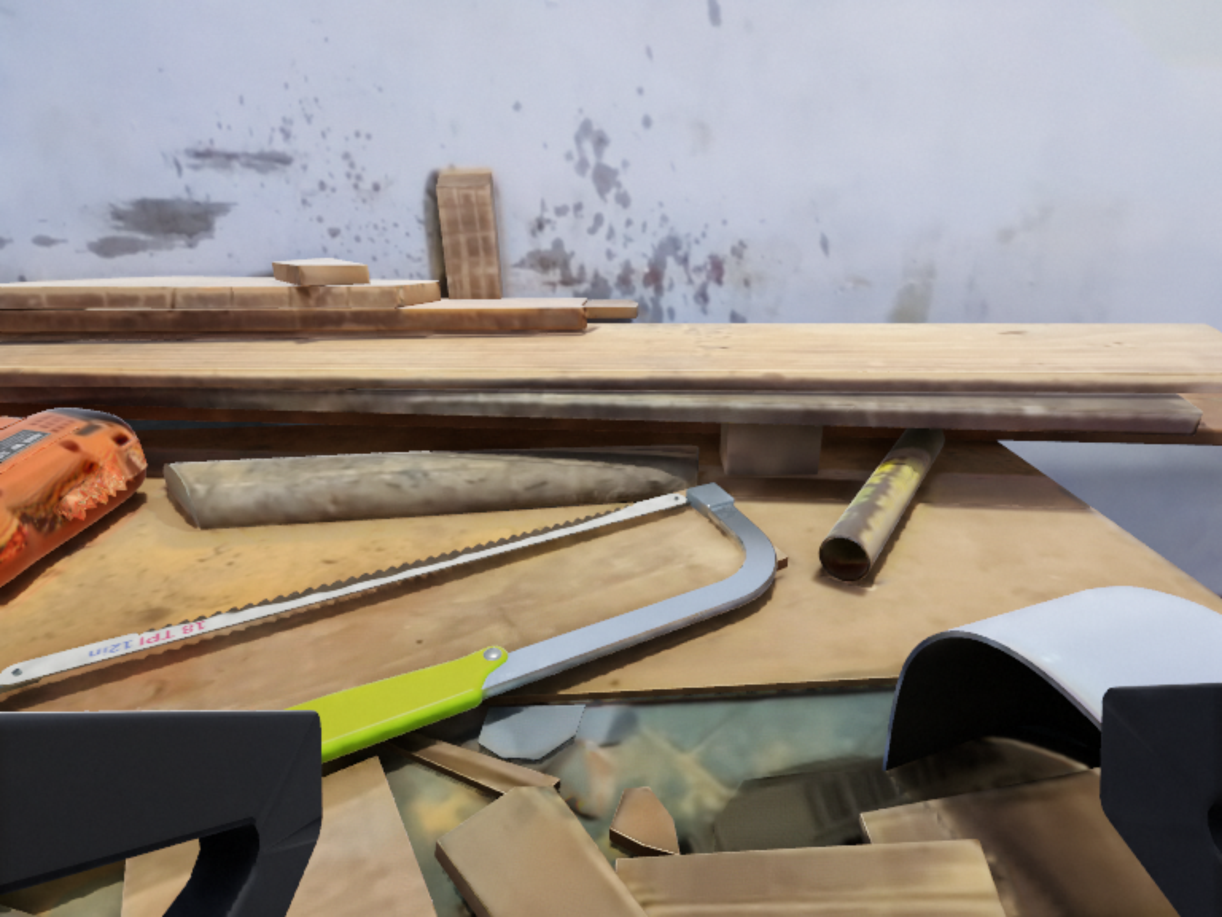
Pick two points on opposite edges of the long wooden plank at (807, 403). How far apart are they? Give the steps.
Physical size ≈ 59.9 cm
Opposite edges: (175, 386), (1202, 415)
Size in the image = √((1202 - 175)² + (415 - 386)²) = 1027 px
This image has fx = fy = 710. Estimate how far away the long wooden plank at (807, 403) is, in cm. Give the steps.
Distance = focal length · physical size / size in the image = 710 · 59.9 / 1027 = 41.4 cm
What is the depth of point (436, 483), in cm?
42.3
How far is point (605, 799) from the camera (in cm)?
24.7
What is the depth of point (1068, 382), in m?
0.410
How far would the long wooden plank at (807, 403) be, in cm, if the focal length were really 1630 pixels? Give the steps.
Distance = focal length · physical size / size in the image = 1630 · 59.9 / 1027 = 95.1 cm
